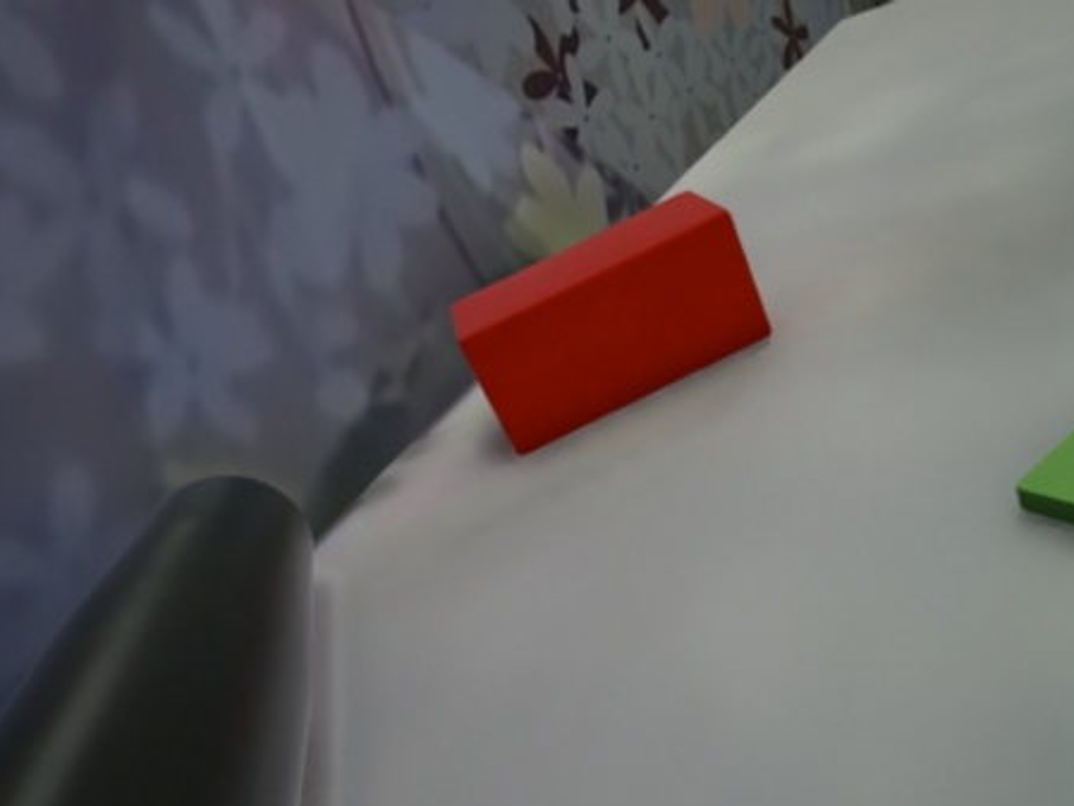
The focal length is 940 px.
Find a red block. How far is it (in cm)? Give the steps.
Pixel: (687, 259)
Edges: (478, 384), (746, 254)
Apparent span = √((746 - 478)² + (384 - 254)²) = 298 px
True span ≈ 6.1 cm
Depth = focal length · true span / apparent span = 940 · 6.1 / 298 = 19.2 cm
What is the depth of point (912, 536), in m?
0.131
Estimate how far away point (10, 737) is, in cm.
10.2
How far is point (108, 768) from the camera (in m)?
0.095
